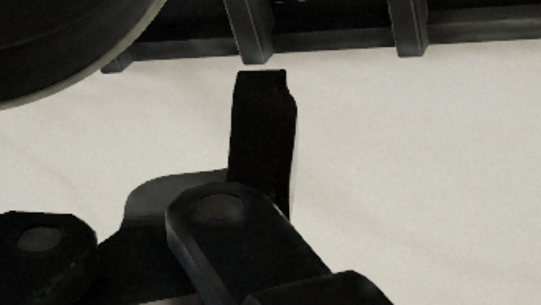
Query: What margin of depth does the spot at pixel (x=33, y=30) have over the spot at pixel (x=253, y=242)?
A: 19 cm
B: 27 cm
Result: A
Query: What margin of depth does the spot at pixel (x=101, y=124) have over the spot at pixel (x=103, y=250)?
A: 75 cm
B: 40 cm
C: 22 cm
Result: B
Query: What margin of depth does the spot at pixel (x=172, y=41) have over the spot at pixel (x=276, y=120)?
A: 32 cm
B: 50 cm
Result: A
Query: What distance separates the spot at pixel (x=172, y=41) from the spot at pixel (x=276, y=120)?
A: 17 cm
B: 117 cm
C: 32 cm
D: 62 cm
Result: C
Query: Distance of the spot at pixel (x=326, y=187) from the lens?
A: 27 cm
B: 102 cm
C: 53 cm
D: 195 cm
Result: C
